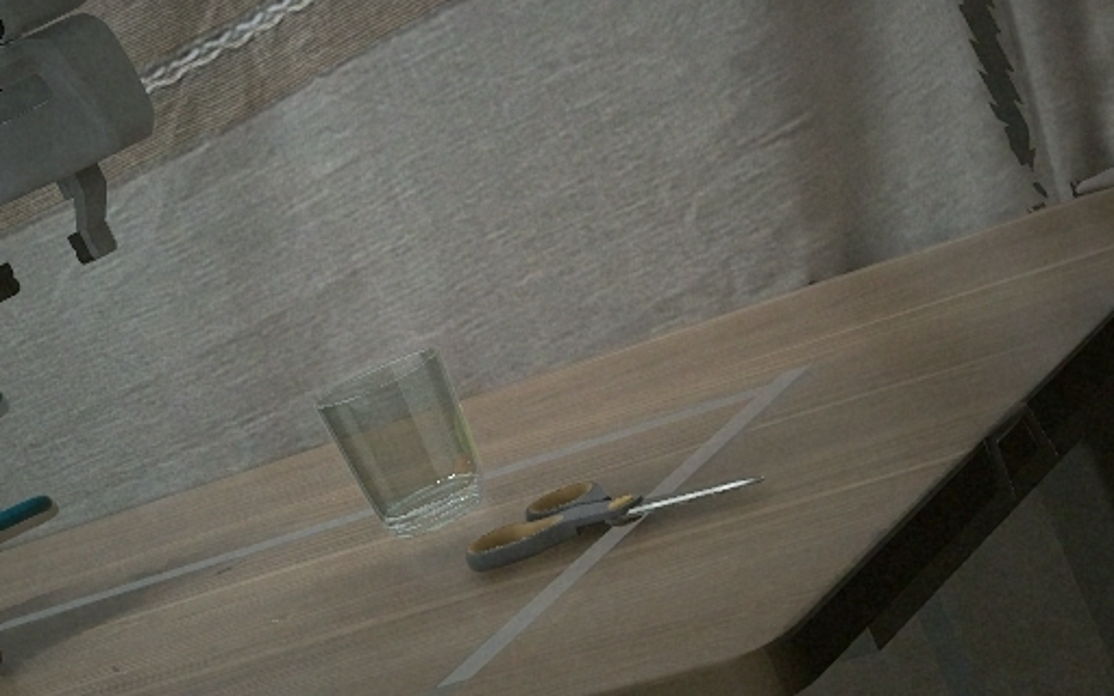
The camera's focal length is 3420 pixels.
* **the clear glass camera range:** 1.9 metres.
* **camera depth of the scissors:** 1.7 metres.
